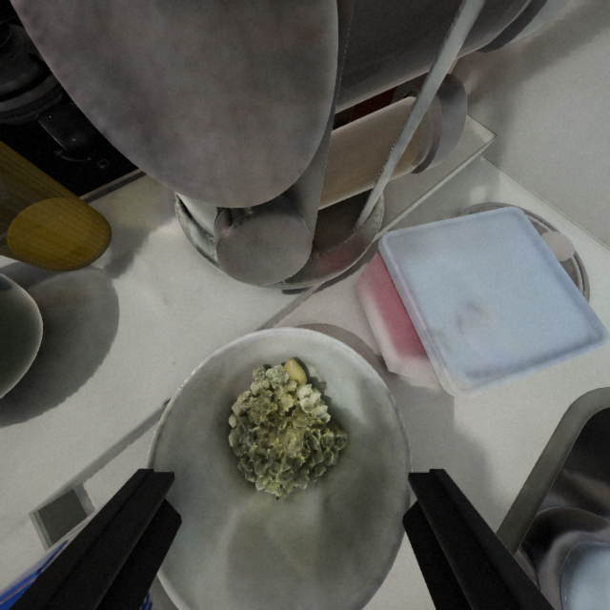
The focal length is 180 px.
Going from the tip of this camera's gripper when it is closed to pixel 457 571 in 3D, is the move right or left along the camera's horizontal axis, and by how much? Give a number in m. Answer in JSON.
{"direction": "right", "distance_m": 0.038}

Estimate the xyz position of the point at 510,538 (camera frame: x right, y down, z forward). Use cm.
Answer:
(15.8, 18.0, 13.9)

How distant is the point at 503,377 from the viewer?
0.096 m

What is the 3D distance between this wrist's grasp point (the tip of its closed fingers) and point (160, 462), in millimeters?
67

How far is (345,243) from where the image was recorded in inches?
5.53

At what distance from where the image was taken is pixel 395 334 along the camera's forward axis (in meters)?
0.135

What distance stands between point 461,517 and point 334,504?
9.5 cm

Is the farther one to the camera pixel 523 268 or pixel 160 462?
pixel 523 268

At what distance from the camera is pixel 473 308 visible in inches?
4.20

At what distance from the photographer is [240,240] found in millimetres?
76

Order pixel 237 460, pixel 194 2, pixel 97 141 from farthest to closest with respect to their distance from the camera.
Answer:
1. pixel 97 141
2. pixel 237 460
3. pixel 194 2

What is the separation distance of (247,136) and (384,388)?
0.370ft

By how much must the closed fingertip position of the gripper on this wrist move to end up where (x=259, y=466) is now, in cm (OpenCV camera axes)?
(-2.5, 4.1, 4.1)

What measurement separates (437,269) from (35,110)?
1.363 ft

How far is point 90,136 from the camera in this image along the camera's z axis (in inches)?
6.80

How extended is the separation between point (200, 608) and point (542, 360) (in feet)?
0.649

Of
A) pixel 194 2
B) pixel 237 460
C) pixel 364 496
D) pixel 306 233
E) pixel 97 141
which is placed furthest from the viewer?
pixel 97 141

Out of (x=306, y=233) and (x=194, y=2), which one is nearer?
(x=194, y=2)

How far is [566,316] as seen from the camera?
0.358 ft

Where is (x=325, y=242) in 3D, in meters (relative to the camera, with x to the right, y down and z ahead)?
(0.016, -0.048, 0.139)

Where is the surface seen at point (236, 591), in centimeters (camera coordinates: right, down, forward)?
(-3.1, 12.9, 8.1)

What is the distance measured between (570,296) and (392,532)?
6.69 inches

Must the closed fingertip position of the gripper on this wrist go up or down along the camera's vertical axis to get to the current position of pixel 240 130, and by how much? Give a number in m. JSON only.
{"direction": "up", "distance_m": 0.099}

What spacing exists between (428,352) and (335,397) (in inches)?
3.15

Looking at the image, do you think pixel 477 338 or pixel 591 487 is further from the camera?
pixel 591 487

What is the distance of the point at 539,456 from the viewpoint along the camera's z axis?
15.7cm

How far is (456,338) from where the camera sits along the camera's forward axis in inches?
3.98
